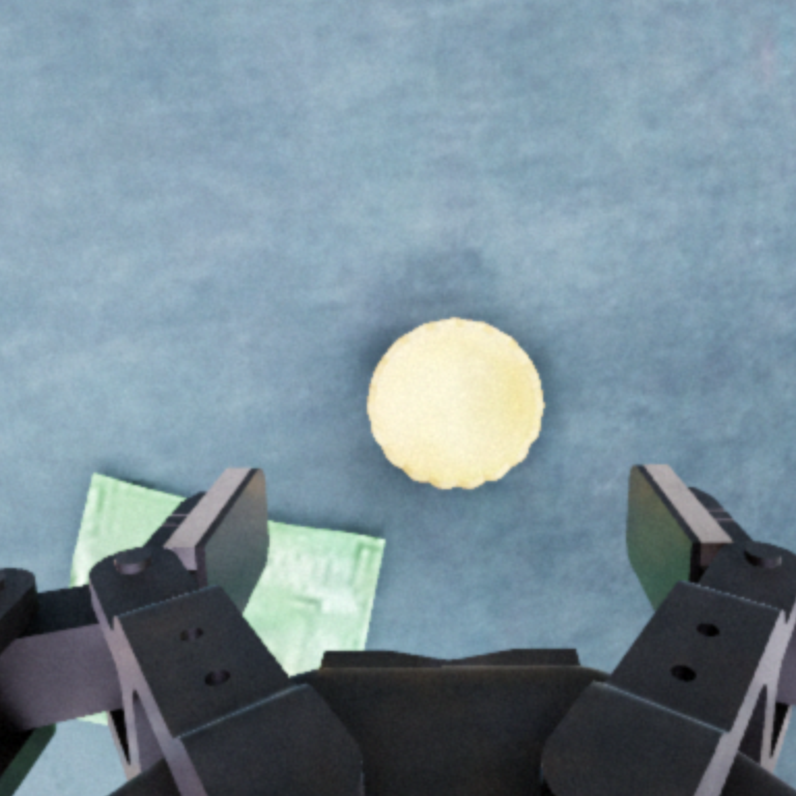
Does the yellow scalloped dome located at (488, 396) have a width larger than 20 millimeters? yep
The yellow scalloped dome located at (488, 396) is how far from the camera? 21 centimeters
